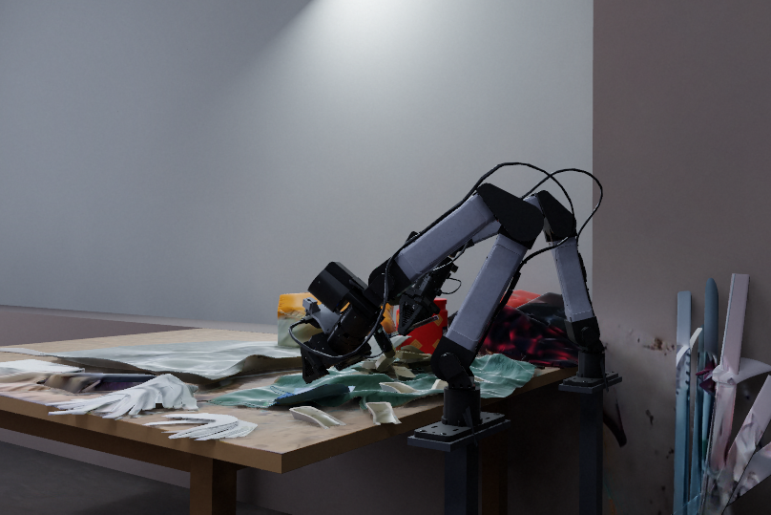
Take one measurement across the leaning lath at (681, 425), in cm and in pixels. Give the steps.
Real size: about 59.5 cm
Endpoints: (680, 508), (684, 291)
Size in pixels = sqrt((684 - 680)^2 + (508 - 291)^2) = 217 px
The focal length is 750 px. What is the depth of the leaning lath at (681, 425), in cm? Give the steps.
Depth = focal length * real size / size in pixels = 750 * 59.5 / 217 = 205.6 cm
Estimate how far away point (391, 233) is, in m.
3.12
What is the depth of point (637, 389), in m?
2.25
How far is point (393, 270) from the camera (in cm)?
126.0
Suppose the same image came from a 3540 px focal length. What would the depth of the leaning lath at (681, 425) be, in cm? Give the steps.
Depth = focal length * real size / size in pixels = 3540 * 59.5 / 217 = 970.6 cm
